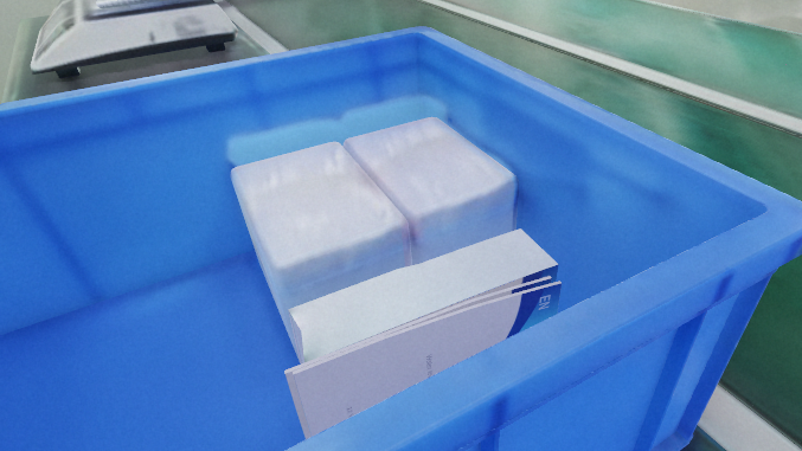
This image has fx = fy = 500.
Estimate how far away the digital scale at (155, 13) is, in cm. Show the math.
Physical size ~ 30.7 cm
Edge pixels: (39, 35), (216, 4)
Size in pixels = sqrt((216 - 39)**2 + (35 - 4)**2) = 180 px
Depth = focal length * physical size / size in pixels = 500 * 30.7 / 180 = 85.3 cm
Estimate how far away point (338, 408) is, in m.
0.237
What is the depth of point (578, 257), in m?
0.326
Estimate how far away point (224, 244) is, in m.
0.426
